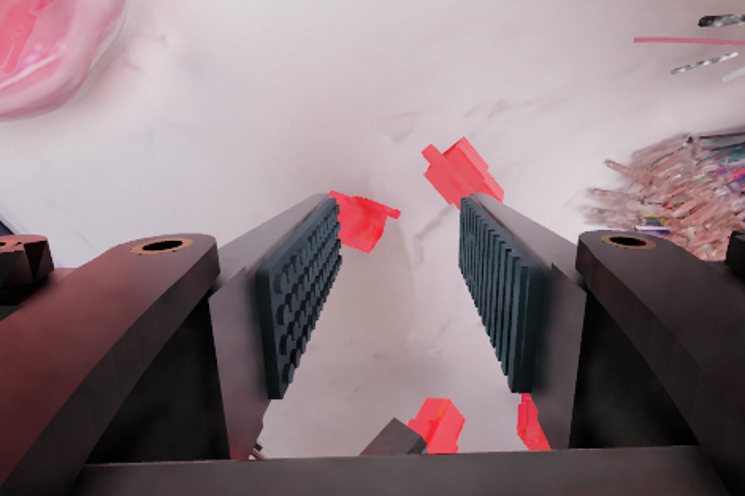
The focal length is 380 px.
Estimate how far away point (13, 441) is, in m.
0.017
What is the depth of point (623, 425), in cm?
4.6
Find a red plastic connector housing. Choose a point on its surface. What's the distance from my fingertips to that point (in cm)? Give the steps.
Where the fingertips would meet: at (399, 234), depth ≈ 11.3 cm
Red plastic connector housing: at (454, 170), depth ≈ 13.9 cm
Forward = object depth − fingertip depth = 13.9 − 11.3 = 2.6 cm
Right of the fingertips ≈ 1.9 cm
Down from the fingertips ≈ -2.2 cm
Total distance = √(forward² + right² + down²) = √(2.6² + 1.9² + (-2.2)²) = 3.9 cm
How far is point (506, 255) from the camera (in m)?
0.064
